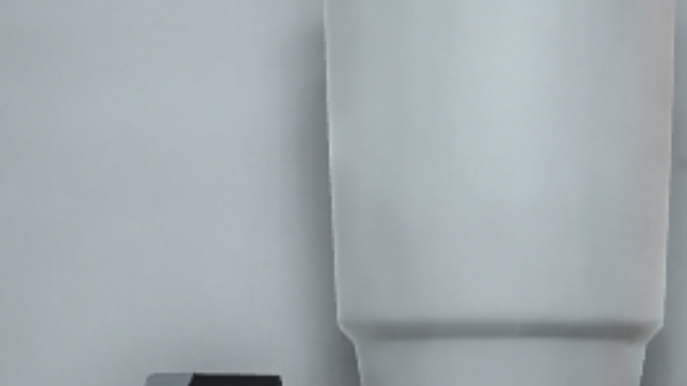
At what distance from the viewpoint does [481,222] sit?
147 mm

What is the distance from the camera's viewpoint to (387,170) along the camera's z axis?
0.502 ft

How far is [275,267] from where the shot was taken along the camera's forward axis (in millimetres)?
186

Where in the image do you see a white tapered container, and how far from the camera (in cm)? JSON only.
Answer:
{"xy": [502, 262], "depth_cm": 14.7}

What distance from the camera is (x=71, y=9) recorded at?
20.0 centimetres

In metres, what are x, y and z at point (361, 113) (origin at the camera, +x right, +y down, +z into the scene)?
(0.002, -0.009, 0.157)

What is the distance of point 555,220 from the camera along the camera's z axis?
0.483ft

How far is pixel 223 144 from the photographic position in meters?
0.192

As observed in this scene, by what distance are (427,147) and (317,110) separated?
0.145 feet

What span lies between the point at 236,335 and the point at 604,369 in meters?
0.053

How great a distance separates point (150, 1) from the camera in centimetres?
20.0

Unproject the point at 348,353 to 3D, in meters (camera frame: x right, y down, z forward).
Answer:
(0.001, 0.021, 0.181)

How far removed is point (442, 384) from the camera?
0.492 ft
